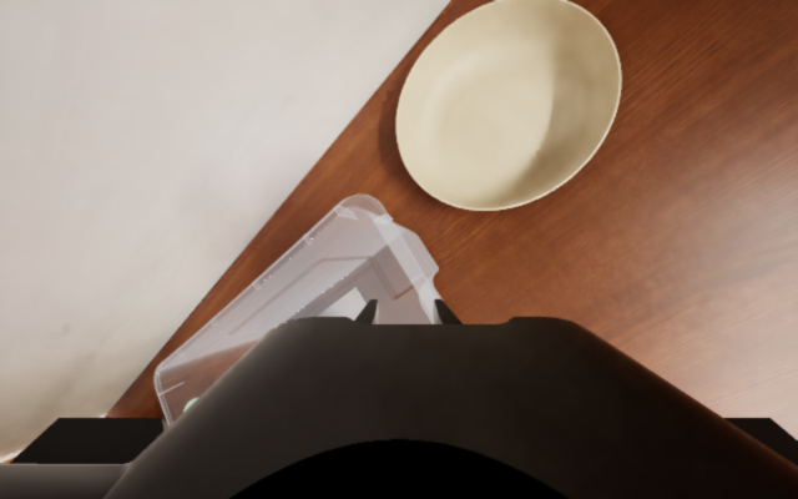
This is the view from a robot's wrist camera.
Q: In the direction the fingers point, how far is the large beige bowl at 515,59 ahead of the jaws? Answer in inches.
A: about 9.1 in
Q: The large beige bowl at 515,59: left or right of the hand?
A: right
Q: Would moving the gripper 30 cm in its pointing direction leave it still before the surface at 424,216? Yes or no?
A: no
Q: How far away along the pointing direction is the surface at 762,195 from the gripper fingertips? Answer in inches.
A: about 3.8 in
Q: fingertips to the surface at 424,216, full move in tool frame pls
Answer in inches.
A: 1.2 in right, 1.0 in down and 7.6 in forward
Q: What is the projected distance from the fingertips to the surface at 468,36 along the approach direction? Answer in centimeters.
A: about 23.9 cm
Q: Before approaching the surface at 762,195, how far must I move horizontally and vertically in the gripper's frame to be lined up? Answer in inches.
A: 11.9 in right and 1.3 in up
